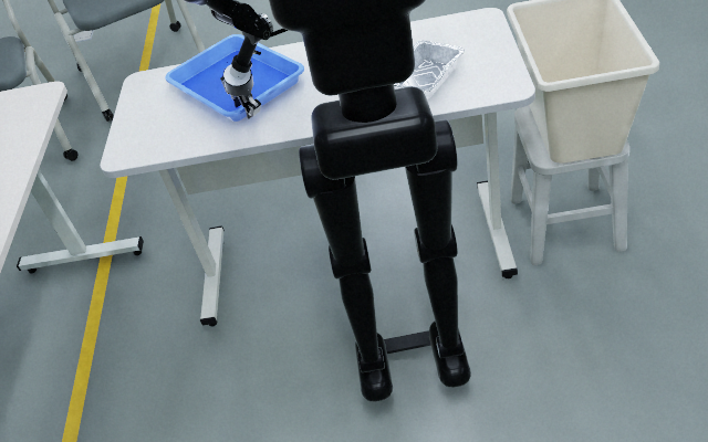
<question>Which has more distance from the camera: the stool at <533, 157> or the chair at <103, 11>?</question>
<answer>chair</answer>
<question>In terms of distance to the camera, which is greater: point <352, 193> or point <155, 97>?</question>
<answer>point <155, 97></answer>
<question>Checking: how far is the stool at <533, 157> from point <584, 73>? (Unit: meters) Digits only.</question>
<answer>0.39</answer>
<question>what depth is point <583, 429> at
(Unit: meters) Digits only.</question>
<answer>2.11</answer>
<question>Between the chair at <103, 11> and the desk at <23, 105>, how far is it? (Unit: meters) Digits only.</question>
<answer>1.22</answer>
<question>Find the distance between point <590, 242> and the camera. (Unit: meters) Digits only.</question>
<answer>2.59</answer>
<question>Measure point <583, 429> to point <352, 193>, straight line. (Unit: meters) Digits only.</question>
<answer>0.98</answer>
